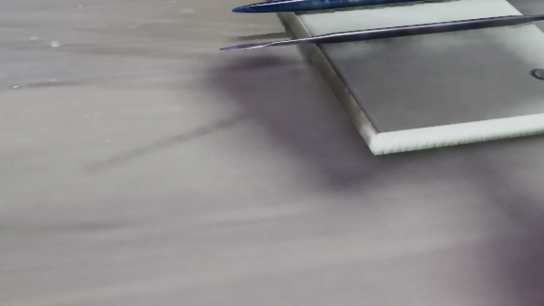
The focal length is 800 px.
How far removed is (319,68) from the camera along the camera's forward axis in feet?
1.163

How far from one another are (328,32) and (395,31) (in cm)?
3.0

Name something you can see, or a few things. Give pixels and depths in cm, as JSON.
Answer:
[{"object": "white board", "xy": [460, 108], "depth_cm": 31.6}]

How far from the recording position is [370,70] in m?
0.338

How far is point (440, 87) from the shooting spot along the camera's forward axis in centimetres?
32.8

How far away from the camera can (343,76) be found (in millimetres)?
333

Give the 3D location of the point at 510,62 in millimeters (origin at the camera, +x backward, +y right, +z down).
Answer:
(-348, 104, -39)

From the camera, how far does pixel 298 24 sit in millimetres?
375

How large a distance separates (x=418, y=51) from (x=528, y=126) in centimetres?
6.2

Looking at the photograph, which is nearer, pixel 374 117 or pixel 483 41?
pixel 374 117

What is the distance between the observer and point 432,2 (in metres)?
0.395

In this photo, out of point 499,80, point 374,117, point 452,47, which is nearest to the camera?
point 374,117

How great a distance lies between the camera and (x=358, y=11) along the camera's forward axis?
15.09 inches

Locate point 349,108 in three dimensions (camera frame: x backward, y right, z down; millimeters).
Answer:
(-324, 31, -18)

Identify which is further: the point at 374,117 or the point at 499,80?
the point at 499,80

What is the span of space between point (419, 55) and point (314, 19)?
0.179ft

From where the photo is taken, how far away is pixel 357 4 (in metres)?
0.383
